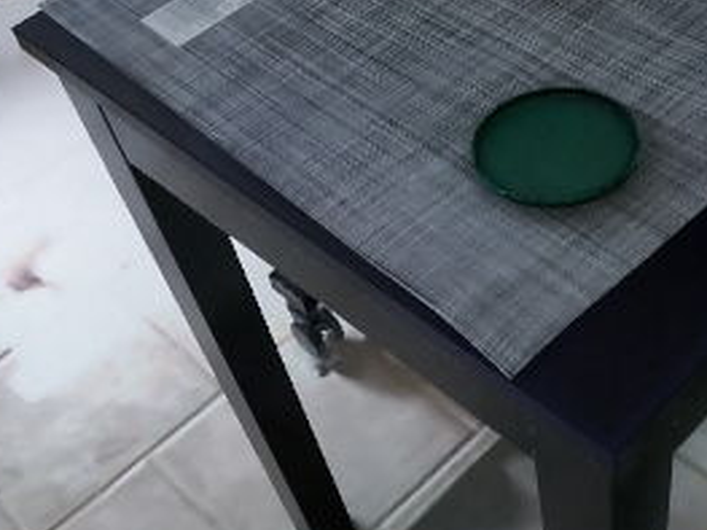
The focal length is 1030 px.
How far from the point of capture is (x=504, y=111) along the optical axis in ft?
1.828

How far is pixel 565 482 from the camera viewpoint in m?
0.503

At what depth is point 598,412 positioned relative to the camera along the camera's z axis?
1.399ft

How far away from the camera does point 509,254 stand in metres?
0.491

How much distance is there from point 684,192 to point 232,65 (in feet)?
0.921

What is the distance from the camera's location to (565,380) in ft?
1.444

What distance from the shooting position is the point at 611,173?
0.510 m

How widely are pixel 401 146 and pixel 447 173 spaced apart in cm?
3.4

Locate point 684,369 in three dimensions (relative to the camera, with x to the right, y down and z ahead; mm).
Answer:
(142, 45, 432)

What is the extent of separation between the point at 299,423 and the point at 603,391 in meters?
0.636

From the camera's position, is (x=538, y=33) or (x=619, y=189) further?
(x=538, y=33)

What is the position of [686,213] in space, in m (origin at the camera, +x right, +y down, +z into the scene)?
(0.160, -0.025, 0.488)

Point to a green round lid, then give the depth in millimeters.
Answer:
(533, 149), 532 millimeters

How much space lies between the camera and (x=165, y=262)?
0.847m

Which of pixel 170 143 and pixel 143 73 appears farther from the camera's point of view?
pixel 143 73

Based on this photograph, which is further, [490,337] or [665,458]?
[665,458]

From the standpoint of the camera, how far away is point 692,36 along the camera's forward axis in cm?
57.3

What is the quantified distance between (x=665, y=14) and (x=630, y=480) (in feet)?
0.899
